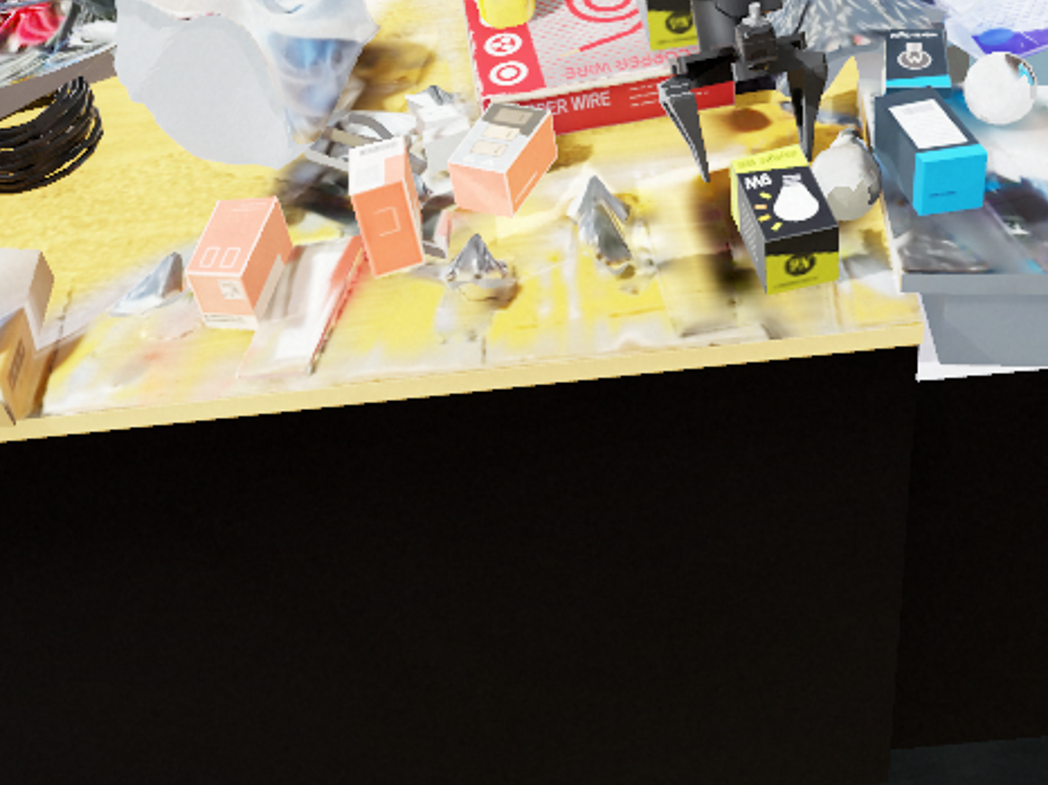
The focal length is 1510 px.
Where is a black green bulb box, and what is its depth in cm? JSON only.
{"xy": [763, 208], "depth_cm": 116.1}
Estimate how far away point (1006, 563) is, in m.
1.459
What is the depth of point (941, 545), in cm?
143.3
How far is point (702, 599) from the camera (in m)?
1.407
